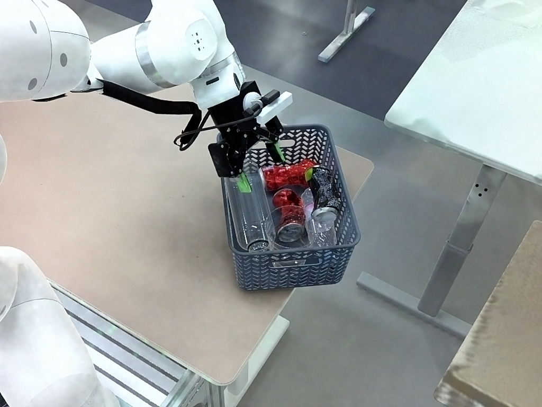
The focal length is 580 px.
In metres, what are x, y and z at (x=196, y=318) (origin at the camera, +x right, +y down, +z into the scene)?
(-0.132, 0.202, 1.020)

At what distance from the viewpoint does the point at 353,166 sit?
1.273 m

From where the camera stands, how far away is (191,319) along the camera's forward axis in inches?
40.06

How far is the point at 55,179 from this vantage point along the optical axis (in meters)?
1.216

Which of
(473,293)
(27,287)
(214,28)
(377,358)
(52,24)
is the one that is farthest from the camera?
(473,293)

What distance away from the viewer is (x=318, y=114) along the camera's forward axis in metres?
2.674

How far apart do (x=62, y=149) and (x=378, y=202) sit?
1398 mm

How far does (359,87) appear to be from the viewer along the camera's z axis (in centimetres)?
281.4

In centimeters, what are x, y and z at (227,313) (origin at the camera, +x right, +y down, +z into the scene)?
(-7.7, 19.6, 102.8)

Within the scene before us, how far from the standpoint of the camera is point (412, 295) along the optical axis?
2.067 metres

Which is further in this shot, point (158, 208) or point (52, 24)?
point (158, 208)

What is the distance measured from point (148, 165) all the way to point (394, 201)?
1.341 metres

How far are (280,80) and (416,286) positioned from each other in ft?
4.119

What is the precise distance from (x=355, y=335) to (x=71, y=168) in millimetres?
1138

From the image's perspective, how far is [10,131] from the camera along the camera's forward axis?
1.305 metres

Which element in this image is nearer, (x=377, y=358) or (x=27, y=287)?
(x=27, y=287)

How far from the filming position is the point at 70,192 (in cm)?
119.5
